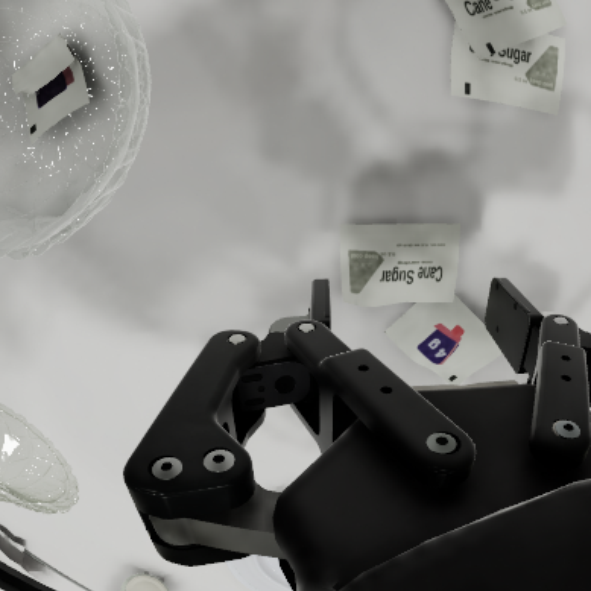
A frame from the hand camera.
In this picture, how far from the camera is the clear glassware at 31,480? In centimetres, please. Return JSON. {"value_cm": 25.7}
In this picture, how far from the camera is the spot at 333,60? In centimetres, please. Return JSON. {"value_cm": 16.0}
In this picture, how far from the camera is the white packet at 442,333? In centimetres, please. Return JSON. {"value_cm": 19.9}
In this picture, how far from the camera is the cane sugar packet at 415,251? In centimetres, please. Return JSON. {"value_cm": 18.6}
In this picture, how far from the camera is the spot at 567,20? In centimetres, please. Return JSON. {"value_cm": 14.0}
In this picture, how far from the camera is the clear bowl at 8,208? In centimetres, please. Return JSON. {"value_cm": 16.9}
